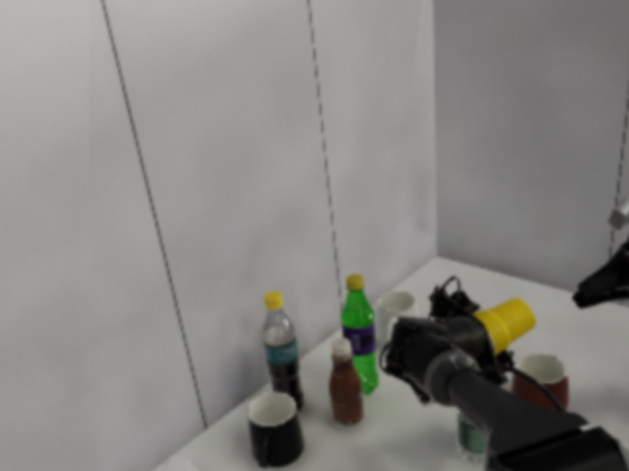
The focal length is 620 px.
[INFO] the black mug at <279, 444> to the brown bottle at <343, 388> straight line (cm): 14.4
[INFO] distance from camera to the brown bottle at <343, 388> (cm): 105.2
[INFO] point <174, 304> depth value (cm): 100.2
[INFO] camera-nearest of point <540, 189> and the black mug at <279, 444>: black mug at <279, 444>
